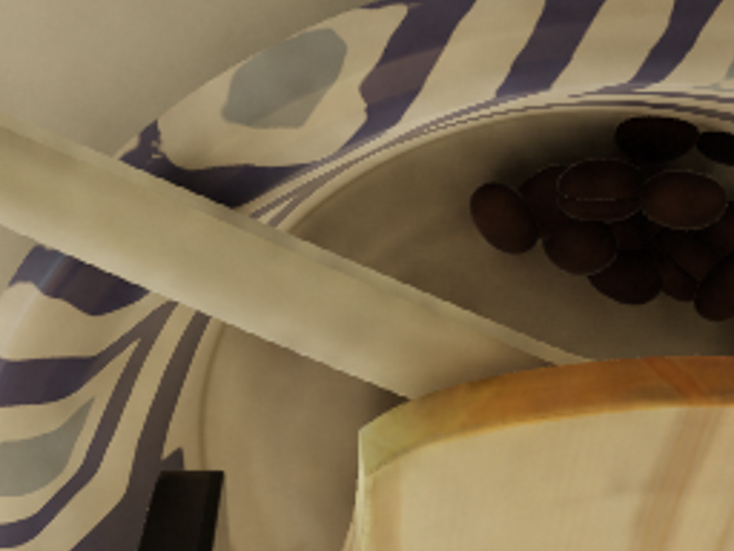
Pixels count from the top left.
Prompt: Where along the depth axis is point [405, 222], counting from the camera?
Response: 19 centimetres

Prompt: For this image, determine the depth of the spoon located at [428, 357].
Response: 16 centimetres

Prompt: What depth does the camera see point [646, 328] at?
Response: 19 centimetres

Prompt: the camera and point [41, 328] more than 40 centimetres apart?
Response: nope

Prompt: How far back from the lens is point [721, 291]?
Response: 18 centimetres

Prompt: If you measured from the camera, would point [245, 256] or point [471, 274] be closer?
Response: point [245, 256]

Prompt: Is the camera more than 39 centimetres away from point [520, 325]?
Response: nope

